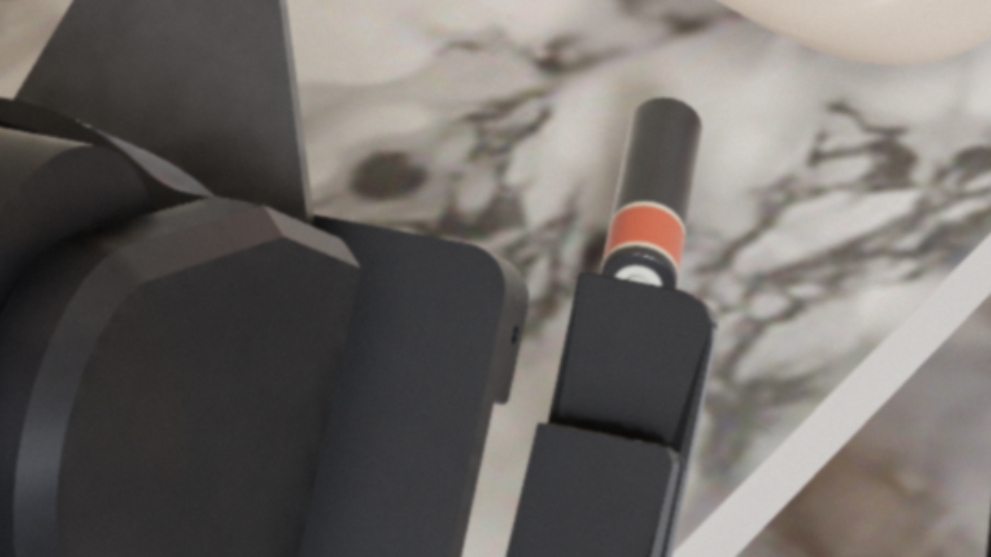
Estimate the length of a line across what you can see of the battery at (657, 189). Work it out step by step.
Actual size ≈ 1.4 cm
Edge pixels: (618, 183), (691, 196)
Size in the image = √((691 − 618)² + (196 − 183)²) = 74 px
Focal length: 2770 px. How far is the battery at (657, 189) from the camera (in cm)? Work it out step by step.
Distance from the camera = focal length × actual size / size in the image = 2770 × 1.4 / 74 = 52.4 cm
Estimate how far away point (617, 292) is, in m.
0.38
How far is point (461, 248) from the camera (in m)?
0.36
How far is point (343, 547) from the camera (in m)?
0.36
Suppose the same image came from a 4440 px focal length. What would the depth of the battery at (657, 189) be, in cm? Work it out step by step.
Distance from the camera = focal length × actual size / size in the image = 4440 × 1.4 / 74 = 84.0 cm
